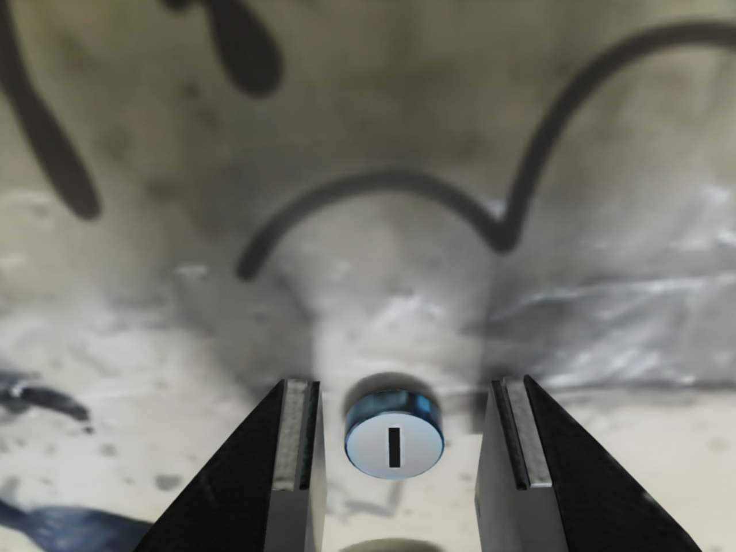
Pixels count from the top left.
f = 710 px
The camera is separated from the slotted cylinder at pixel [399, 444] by 12.1 cm.
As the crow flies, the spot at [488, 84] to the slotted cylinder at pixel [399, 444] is 6.1 cm.
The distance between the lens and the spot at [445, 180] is 9.9 cm.
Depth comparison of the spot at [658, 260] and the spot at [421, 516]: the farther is the spot at [421, 516].
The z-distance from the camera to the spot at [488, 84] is 9.1 cm.
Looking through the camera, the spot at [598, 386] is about 12.1 cm away.
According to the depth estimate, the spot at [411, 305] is 11.1 cm from the camera.
